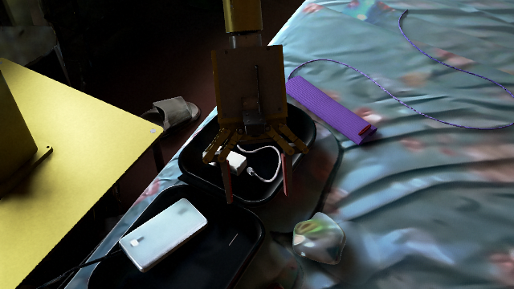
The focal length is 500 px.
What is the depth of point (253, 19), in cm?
62.4
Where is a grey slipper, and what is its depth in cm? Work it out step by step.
Location: (165, 115)
Edge pixels: (162, 100), (176, 128)
Size in the image = √((176 − 162)² + (128 − 100)²) = 31 px
Physical size ≈ 9.3 cm
Depth = focal length × physical size / size in the image = 500 × 9.3 / 31 = 150.0 cm
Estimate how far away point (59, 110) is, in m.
1.11
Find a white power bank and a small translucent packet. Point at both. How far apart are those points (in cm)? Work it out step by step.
White power bank: at (177, 221), depth ≈ 77.8 cm
Small translucent packet: at (320, 242), depth ≈ 76.6 cm
Gap in the image plane ≈ 22.2 cm
Depth gap = 77.8 − 76.6 = 1.2 cm
Straight-line distance = √(gap in the image plane² + depth gap²) = √(22.2² + 1.2²) = 22.2 cm
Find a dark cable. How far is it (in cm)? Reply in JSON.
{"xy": [72, 270], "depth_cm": 70.5}
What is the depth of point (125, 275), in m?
0.74
